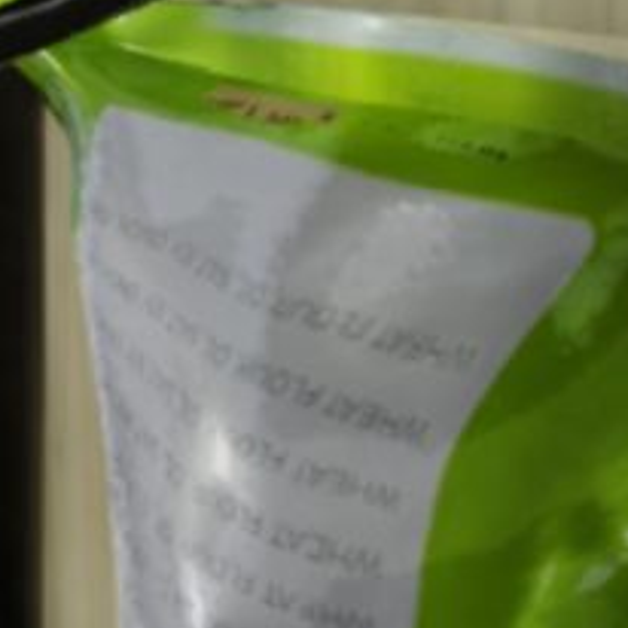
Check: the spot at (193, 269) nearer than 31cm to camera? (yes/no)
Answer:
Yes
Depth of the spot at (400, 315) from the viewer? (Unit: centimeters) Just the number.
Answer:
17
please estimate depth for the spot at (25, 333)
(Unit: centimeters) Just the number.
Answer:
35
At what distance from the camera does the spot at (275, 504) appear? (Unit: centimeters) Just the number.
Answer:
16
